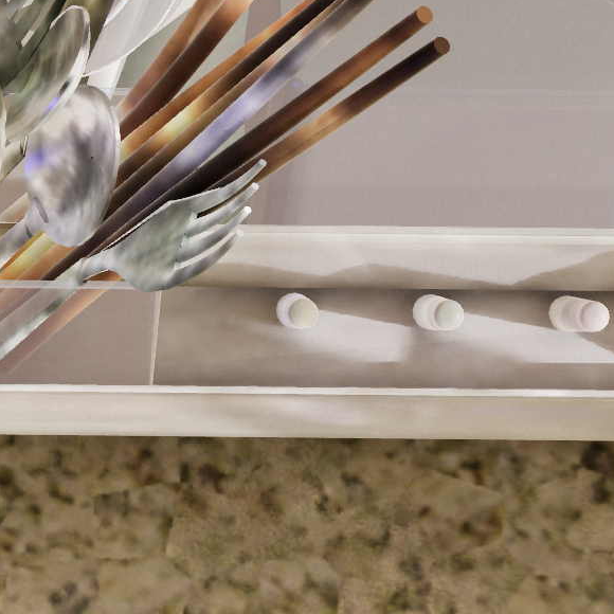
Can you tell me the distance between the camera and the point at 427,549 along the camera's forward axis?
3.460 feet

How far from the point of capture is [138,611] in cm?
104.4

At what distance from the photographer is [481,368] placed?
1014mm

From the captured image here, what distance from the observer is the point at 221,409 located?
984 mm

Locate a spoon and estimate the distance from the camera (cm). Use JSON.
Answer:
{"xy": [57, 82], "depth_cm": 87.0}

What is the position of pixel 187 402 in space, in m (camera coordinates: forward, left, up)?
(0.979, 0.032, -0.026)

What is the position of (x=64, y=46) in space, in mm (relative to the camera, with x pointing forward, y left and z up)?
(872, 59, 63)

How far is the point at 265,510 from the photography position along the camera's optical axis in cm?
105.7

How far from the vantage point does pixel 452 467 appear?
41.92 inches

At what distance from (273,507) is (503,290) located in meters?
0.10

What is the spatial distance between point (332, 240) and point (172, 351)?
5.7 cm

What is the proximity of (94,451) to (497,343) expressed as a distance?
12.8 centimetres

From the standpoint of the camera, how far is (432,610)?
1.05 m

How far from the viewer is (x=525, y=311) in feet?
3.35
